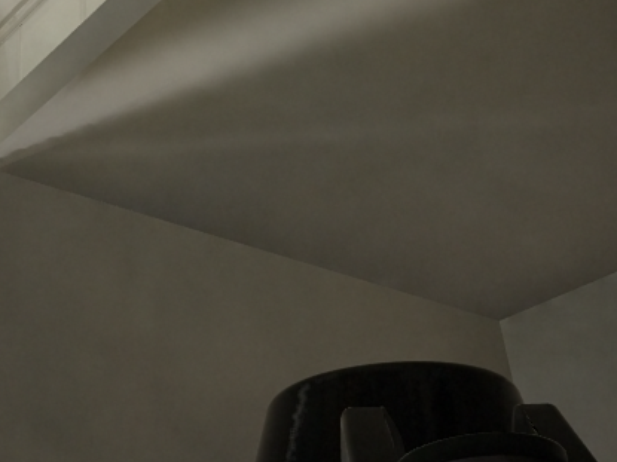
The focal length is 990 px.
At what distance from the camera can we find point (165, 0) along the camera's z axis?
25.0 cm

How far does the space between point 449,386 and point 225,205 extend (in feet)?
0.49

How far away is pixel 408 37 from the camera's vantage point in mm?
277

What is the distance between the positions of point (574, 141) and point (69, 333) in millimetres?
180

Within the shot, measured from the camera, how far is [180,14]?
0.838 feet

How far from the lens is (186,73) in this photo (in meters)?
0.28

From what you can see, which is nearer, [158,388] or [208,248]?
[158,388]

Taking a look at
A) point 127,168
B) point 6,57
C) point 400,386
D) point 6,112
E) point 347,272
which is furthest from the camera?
point 6,57

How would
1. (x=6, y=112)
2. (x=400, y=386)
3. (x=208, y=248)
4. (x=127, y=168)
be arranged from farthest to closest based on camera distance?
1. (x=208, y=248)
2. (x=127, y=168)
3. (x=6, y=112)
4. (x=400, y=386)

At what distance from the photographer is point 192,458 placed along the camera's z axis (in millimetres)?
319

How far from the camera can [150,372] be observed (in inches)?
12.67

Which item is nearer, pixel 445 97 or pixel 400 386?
pixel 400 386

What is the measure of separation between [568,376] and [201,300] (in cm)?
19.5

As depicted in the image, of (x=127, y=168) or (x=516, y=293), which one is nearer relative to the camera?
(x=127, y=168)

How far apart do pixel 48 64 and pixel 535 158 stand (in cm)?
16.8

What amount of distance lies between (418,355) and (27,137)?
0.21 metres

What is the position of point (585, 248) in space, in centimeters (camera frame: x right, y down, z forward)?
(11.7, 0.8, 42.6)

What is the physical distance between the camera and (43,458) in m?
0.28

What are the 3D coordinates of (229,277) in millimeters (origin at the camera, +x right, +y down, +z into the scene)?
(-29, 17, 367)

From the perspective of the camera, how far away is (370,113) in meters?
0.31

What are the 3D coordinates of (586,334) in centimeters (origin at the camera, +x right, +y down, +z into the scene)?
(12.7, 4.8, 45.7)

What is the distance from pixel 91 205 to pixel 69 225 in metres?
0.01

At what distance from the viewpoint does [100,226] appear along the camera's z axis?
33.2 cm
